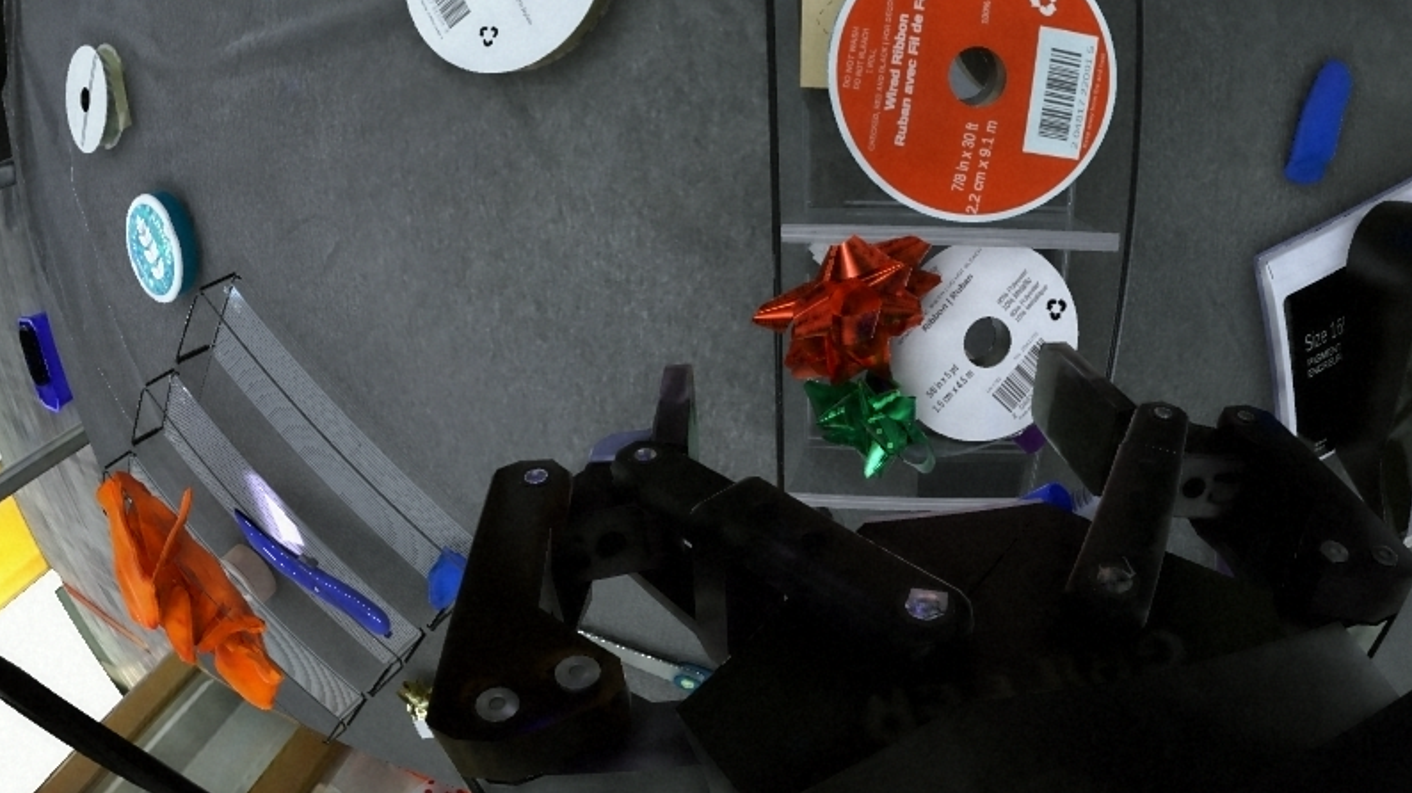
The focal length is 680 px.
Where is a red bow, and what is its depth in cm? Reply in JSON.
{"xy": [836, 335], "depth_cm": 22.2}
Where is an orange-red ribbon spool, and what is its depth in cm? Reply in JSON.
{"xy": [1032, 107], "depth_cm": 20.5}
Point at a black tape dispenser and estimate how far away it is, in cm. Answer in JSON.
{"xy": [1398, 470], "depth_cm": 20.3}
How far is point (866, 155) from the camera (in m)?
0.216
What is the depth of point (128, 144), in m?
0.341
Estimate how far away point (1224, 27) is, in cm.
22.0
